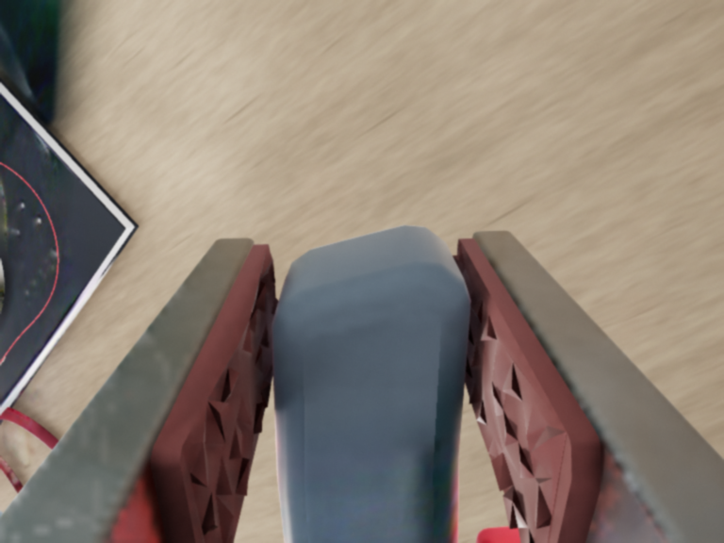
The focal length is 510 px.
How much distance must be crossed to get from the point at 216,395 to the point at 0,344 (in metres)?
0.335

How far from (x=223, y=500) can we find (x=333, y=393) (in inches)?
0.68

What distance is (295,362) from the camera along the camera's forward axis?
2.18 inches

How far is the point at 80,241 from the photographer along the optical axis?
270mm

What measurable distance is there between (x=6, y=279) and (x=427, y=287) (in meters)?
0.320

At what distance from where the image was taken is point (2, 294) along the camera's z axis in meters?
0.294

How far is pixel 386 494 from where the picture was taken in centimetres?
6.3

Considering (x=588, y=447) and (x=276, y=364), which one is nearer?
(x=588, y=447)

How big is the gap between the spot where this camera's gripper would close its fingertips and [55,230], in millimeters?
261

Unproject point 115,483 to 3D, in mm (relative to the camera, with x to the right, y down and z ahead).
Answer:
(-15, 13, 31)

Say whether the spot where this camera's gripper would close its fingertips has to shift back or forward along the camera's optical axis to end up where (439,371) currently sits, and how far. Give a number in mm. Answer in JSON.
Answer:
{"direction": "back", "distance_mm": 17}

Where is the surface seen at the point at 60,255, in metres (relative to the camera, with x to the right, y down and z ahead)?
(-0.163, -0.008, 0.276)

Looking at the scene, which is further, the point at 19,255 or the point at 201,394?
the point at 19,255

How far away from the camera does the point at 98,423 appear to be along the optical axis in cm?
3.5

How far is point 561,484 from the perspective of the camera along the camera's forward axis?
0.036 meters

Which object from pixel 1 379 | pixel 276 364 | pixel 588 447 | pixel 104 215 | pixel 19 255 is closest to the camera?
pixel 588 447

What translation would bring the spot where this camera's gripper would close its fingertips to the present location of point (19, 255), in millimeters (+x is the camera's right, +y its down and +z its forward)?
(-193, -13, 213)

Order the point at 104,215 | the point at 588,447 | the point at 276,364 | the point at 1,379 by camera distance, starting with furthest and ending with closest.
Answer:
the point at 1,379 > the point at 104,215 > the point at 276,364 > the point at 588,447

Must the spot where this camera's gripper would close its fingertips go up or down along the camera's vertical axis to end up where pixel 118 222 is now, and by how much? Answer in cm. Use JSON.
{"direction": "up", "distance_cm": 2.8}

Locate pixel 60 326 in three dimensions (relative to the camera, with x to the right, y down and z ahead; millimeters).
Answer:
(-173, 32, 293)

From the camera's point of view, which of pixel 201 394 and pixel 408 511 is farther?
pixel 408 511

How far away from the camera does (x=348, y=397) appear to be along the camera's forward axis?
0.057 meters

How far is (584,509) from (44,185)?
0.999 ft

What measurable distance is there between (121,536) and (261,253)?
40mm

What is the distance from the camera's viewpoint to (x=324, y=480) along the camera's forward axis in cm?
6.2

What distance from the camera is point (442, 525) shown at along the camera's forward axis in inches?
2.59

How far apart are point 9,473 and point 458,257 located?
1.275 ft
